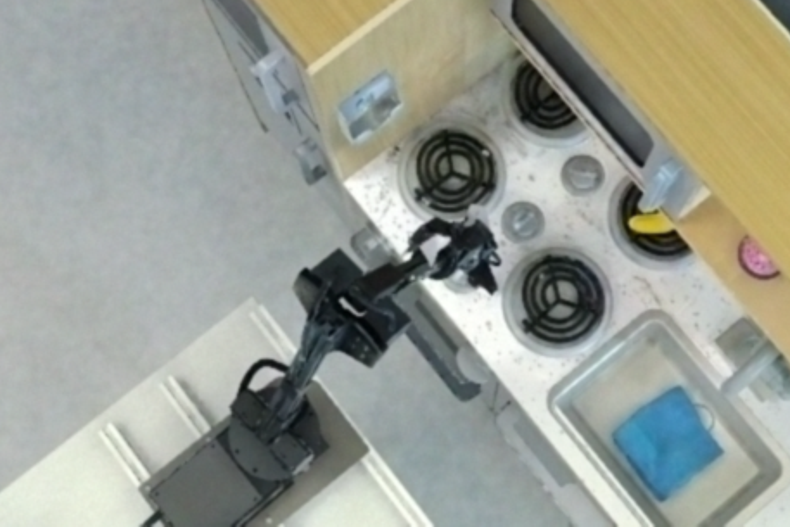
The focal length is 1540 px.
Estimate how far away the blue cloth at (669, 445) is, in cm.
182.0
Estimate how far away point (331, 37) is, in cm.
149.5
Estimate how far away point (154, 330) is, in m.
2.48
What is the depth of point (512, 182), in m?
1.91
